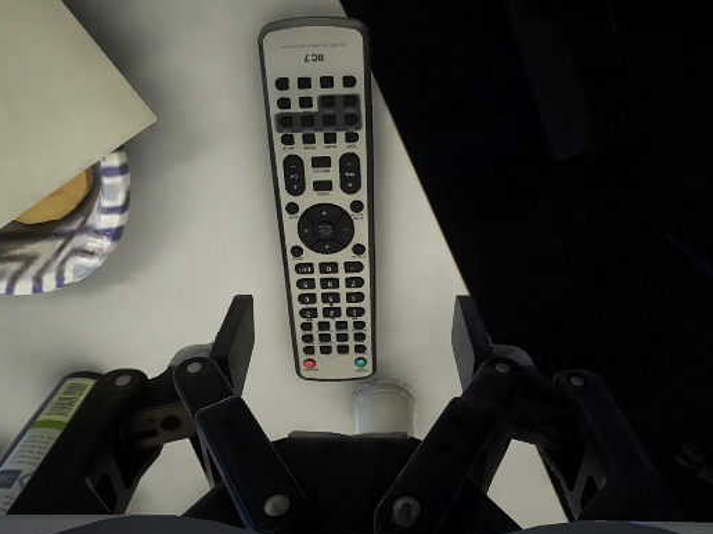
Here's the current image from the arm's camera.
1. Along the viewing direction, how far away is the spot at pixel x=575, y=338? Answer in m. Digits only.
1.265
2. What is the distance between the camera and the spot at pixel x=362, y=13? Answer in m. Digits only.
0.917
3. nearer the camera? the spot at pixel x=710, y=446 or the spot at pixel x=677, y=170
spot at pixel x=677, y=170
